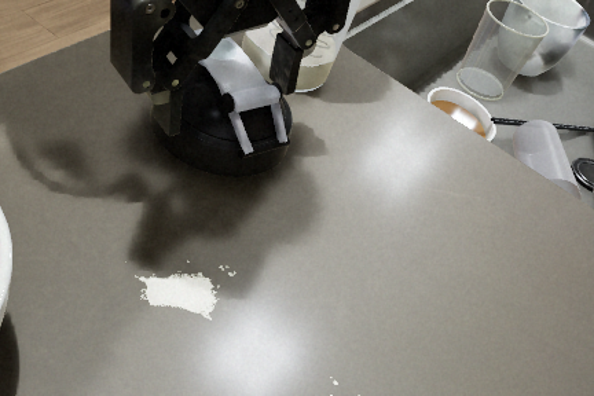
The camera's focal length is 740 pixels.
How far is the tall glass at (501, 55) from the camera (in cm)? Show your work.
Actual span ~ 13.6 cm
Edges: (482, 100), (523, 4)
Span in pixels = sqrt((523 - 482)**2 + (100 - 4)**2) = 104 px
Depth = focal length * actual span / span in pixels = 740 * 13.6 / 104 = 96.8 cm
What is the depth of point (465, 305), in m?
0.460
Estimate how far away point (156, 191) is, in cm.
45.6
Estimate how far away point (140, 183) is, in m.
0.457
